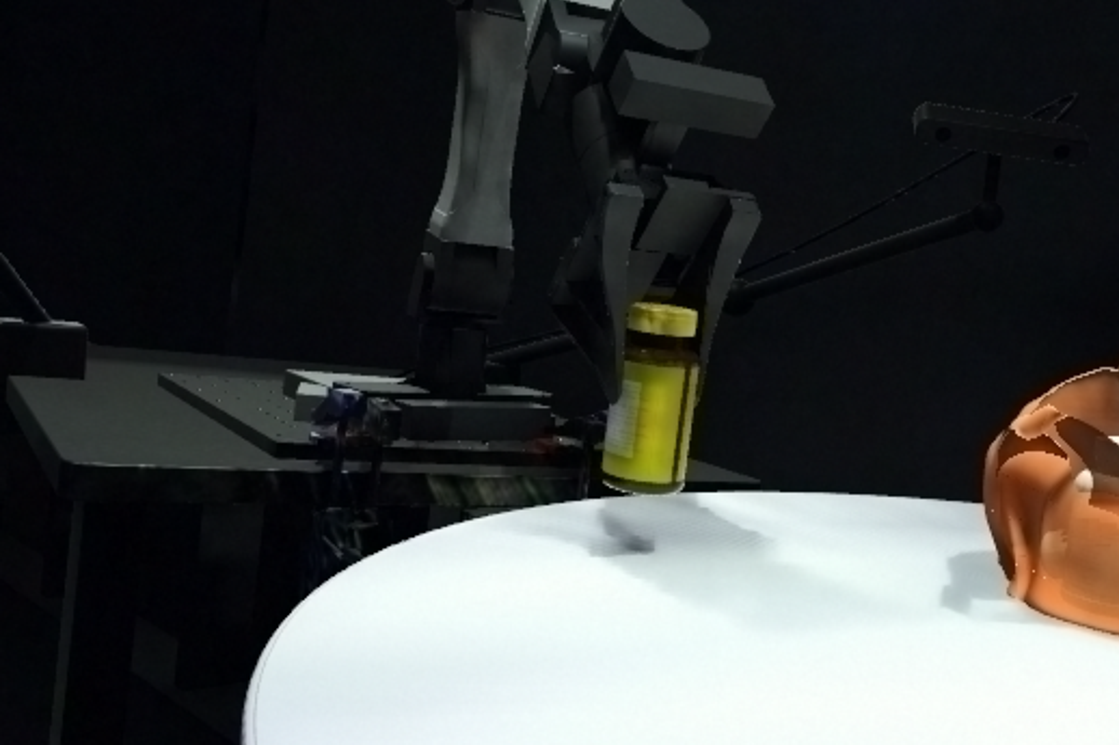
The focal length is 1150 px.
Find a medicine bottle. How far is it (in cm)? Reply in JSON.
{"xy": [668, 374], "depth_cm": 65.3}
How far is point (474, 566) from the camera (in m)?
0.604
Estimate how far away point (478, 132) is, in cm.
98.7
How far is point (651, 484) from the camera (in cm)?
66.0
